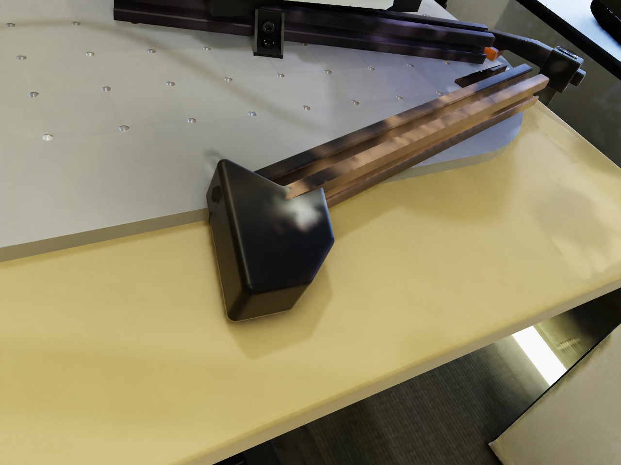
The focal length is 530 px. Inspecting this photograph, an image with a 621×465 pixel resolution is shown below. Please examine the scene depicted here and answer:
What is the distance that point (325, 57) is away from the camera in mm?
414

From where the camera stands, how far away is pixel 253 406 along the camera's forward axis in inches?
8.58

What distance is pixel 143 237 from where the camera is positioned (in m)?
0.265

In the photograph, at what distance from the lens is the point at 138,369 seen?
218 millimetres

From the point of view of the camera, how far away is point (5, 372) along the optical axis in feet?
0.672

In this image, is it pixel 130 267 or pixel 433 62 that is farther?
pixel 433 62

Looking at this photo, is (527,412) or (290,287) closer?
(290,287)

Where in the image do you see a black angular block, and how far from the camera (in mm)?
(254,259), 228 mm

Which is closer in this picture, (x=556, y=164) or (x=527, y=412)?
(x=556, y=164)

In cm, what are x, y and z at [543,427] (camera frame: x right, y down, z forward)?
(40.1, 33.6, 91.3)

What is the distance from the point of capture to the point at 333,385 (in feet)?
0.763

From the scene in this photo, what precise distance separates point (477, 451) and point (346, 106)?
0.911 metres

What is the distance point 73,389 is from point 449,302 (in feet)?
0.602

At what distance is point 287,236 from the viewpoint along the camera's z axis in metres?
0.243

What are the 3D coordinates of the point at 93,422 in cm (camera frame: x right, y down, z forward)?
(-8.1, 7.2, 20.0)

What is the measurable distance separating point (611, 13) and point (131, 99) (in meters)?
0.662

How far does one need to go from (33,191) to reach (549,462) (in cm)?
95.5

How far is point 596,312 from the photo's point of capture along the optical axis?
139.9 cm
